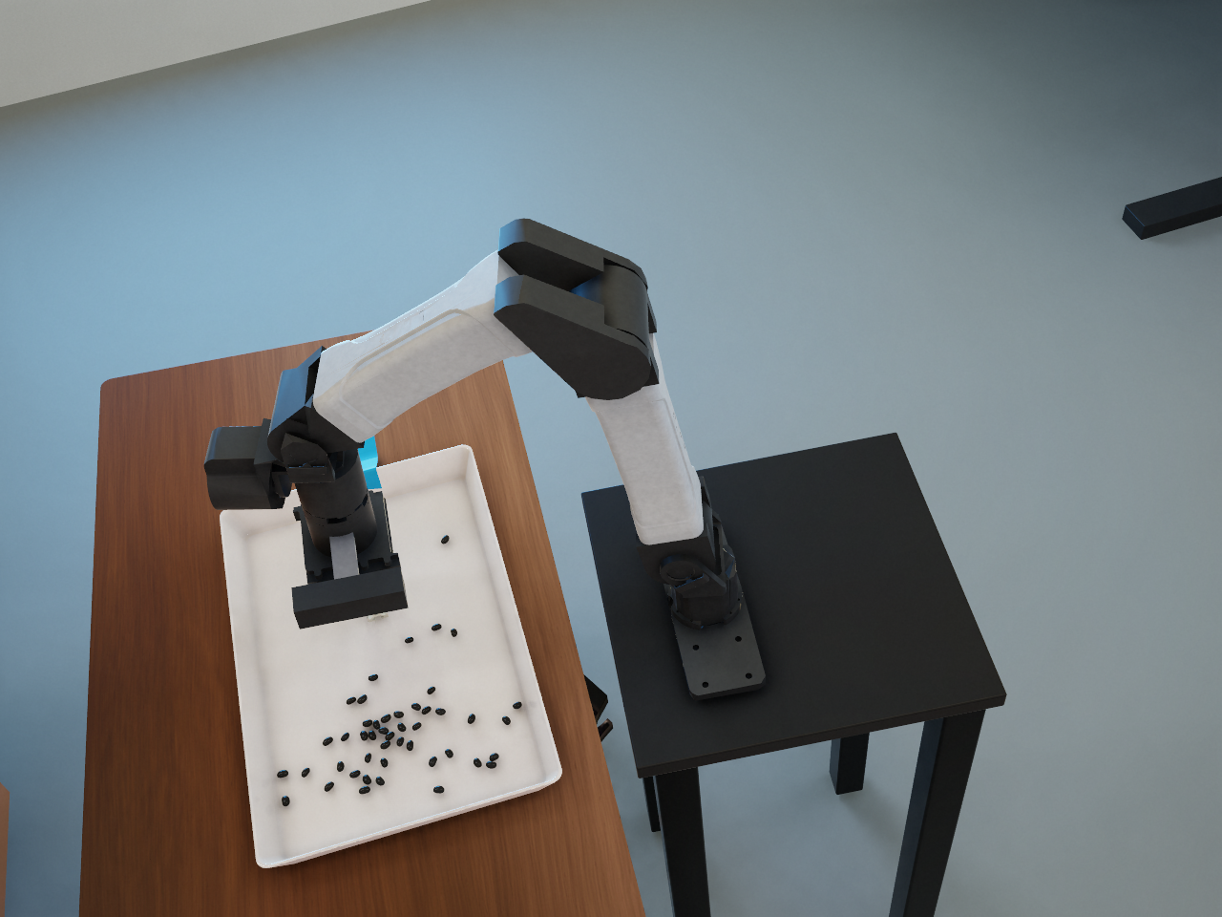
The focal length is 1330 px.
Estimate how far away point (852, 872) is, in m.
1.829
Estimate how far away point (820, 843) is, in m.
1.860
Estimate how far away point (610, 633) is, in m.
1.256
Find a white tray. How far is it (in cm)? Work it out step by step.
Pixel: (282, 698)
Opposite edges: (237, 692), (518, 613)
Span in pixels = sqrt((518 - 237)**2 + (692 - 613)**2) = 292 px
True span ~ 26.5 cm
Depth = focal length * true span / span in pixels = 1330 * 26.5 / 292 = 120.7 cm
